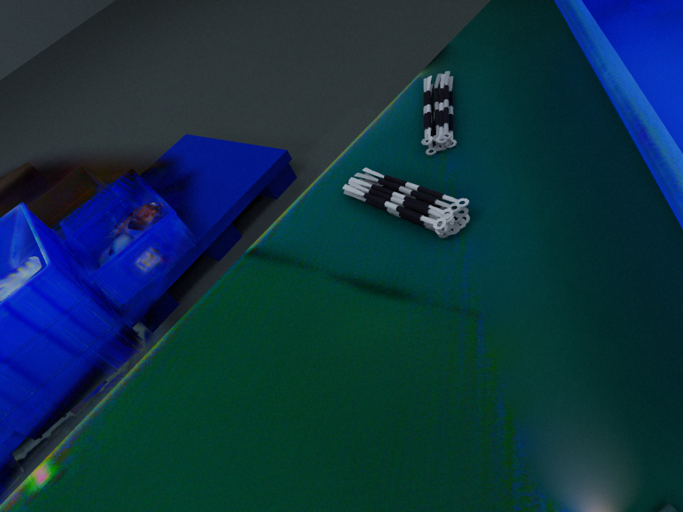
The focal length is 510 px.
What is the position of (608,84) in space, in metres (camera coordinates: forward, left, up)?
(0.254, -0.134, 0.086)

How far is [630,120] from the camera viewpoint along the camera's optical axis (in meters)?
0.230

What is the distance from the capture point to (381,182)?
37.3cm

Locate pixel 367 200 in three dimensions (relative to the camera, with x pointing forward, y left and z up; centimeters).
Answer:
(37.2, -2.0, 4.1)

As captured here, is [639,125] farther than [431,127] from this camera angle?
No

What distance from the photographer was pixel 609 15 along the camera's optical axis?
0.419 meters

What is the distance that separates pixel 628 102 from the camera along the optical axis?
236 mm

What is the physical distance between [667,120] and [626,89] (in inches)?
3.94

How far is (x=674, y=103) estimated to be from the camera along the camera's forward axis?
0.323m

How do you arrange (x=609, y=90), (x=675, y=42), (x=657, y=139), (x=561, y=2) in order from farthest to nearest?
(x=675, y=42) > (x=561, y=2) > (x=609, y=90) > (x=657, y=139)

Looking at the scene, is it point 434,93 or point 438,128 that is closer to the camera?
point 438,128

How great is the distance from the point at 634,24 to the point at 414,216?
248 mm

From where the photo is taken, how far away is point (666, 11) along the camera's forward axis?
39.1 centimetres

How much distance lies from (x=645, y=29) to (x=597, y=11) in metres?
0.050

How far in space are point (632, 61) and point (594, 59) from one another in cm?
12.8

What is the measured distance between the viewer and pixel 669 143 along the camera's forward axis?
0.687 ft

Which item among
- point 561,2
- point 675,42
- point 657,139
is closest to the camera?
point 657,139

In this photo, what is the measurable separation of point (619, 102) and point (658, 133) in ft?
0.107

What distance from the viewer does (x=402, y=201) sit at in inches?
13.64

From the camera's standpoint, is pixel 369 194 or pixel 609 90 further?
pixel 369 194

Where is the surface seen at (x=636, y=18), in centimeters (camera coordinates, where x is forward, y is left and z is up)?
(40.1, -23.5, 18.8)

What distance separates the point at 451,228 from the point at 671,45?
21.4 centimetres

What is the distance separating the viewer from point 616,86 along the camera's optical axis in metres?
0.247
